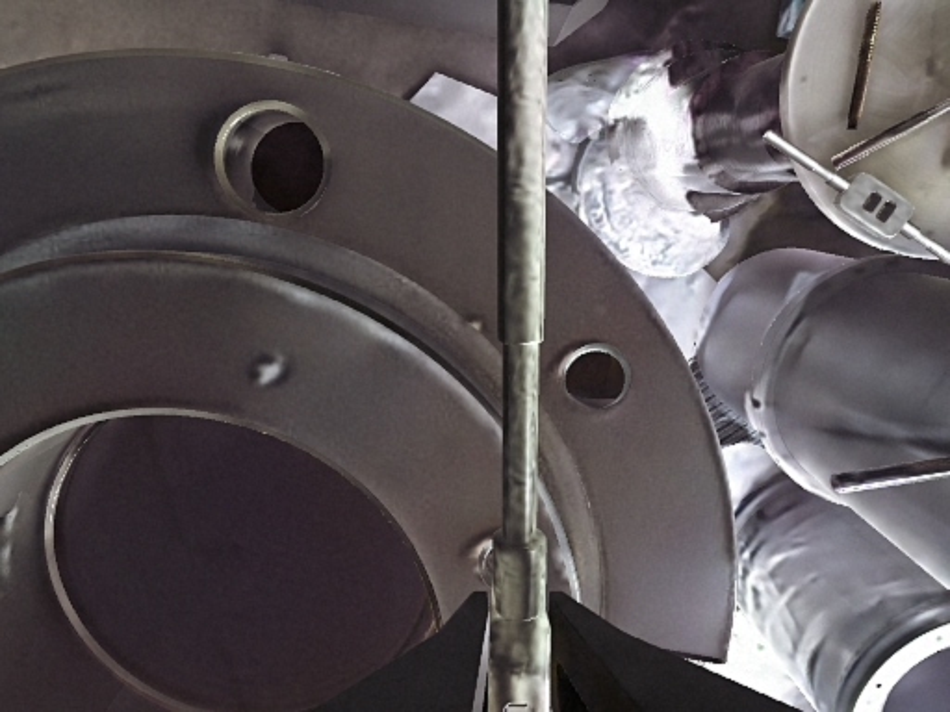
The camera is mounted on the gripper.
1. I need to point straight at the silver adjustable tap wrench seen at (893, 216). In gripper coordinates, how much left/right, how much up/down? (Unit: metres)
0.269 m right, 0.068 m up
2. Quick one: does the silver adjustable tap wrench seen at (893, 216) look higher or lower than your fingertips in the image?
higher
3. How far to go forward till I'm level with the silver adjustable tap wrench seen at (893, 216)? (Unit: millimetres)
approximately 348 mm
